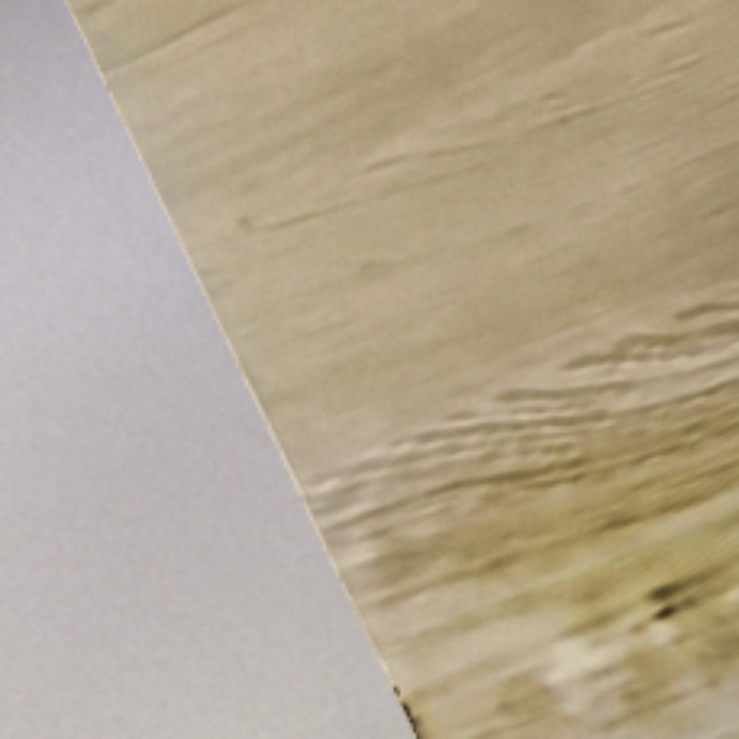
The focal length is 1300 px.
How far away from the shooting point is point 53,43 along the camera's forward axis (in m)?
1.015

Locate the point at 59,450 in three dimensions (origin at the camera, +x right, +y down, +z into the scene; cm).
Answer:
(-24.4, 6.0, 107.5)

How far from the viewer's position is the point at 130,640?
3.598 ft

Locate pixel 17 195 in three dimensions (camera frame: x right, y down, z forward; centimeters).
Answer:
(-27.6, -14.0, 104.1)

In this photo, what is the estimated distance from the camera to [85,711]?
1.112 meters

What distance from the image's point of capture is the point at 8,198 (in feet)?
3.419

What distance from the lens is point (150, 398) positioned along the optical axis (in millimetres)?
1058

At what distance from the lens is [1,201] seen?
1.043m

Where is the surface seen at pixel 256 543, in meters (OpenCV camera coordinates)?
(-0.088, 0.135, 1.069)

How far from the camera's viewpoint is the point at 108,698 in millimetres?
1108

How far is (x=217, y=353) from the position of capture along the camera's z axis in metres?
1.044

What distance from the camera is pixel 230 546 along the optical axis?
3.518 ft
